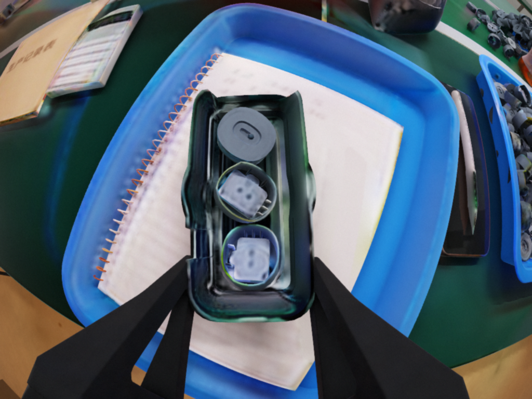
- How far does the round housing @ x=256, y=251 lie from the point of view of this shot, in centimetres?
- 10.3 centimetres
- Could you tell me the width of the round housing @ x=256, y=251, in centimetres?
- 2.5 centimetres
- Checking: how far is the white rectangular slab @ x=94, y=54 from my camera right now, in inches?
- 6.2 inches
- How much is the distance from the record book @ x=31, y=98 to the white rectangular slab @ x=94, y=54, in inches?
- 4.2 inches
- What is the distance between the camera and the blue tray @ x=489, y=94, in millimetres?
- 150 millimetres
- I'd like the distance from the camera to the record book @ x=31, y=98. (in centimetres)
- 15.1 centimetres
